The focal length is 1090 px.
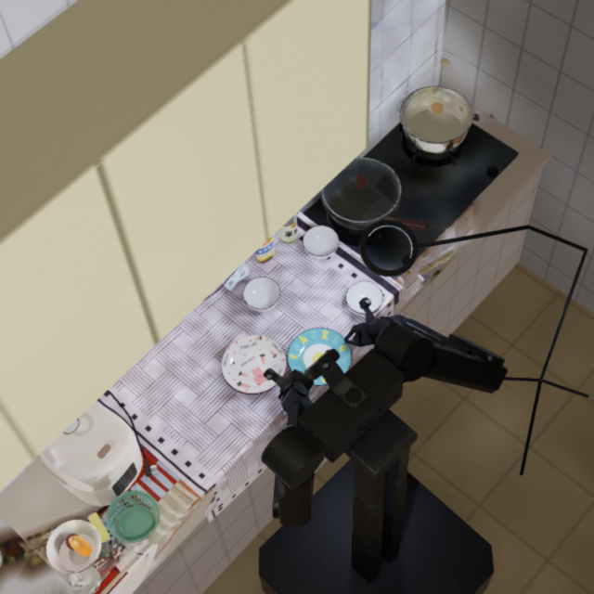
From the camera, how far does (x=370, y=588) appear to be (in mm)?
3548

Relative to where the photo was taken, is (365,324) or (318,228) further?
(318,228)

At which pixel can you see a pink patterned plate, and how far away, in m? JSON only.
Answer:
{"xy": [265, 351], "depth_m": 3.348}

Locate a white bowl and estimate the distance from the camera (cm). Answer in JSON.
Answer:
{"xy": [264, 300], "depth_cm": 345.1}

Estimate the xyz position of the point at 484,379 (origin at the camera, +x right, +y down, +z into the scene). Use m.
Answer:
(0.511, 0.224, 2.980)

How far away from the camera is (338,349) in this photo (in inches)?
131.88

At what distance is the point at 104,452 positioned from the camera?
2991 mm

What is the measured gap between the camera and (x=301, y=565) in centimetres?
359.6

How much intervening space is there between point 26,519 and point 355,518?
0.944 metres

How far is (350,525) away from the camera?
143.98 inches

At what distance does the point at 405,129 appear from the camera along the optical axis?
3680 mm

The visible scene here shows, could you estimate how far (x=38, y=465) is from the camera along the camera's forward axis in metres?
3.215

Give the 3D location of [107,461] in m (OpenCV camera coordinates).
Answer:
(-0.518, 0.450, 2.981)

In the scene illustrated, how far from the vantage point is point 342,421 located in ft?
8.654

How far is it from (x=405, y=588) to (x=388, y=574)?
0.235ft

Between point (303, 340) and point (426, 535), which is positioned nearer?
point (303, 340)

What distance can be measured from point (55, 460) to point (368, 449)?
88.4 centimetres

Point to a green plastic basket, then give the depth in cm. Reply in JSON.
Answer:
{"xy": [135, 531], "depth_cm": 309.9}

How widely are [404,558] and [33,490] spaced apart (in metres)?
1.231

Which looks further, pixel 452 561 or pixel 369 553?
pixel 452 561
